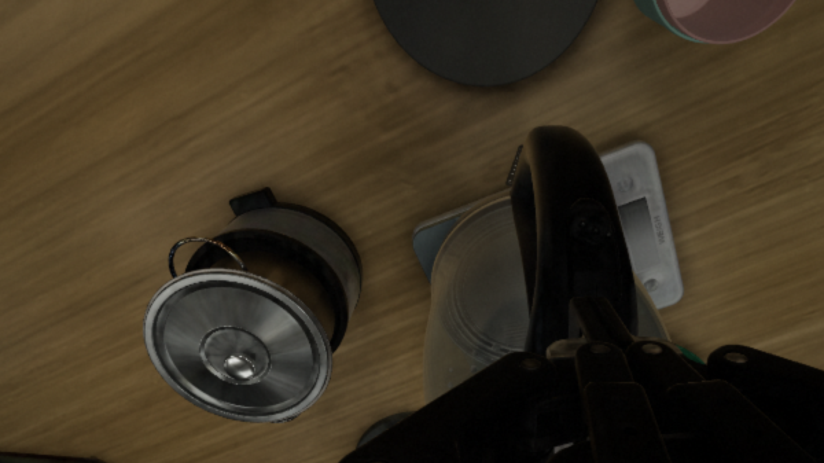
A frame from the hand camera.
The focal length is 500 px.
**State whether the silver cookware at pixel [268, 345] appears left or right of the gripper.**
left

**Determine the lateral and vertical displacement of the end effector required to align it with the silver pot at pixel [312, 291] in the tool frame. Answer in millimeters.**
left by 152 mm, down by 55 mm

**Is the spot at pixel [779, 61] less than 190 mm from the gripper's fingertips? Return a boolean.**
false

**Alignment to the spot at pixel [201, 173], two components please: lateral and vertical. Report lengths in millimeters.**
left by 259 mm, up by 15 mm

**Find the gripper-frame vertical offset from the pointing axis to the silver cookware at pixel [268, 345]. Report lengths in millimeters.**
down by 78 mm

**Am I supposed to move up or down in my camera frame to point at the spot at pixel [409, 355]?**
down

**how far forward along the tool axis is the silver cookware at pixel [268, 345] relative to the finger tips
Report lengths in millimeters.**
around 137 mm

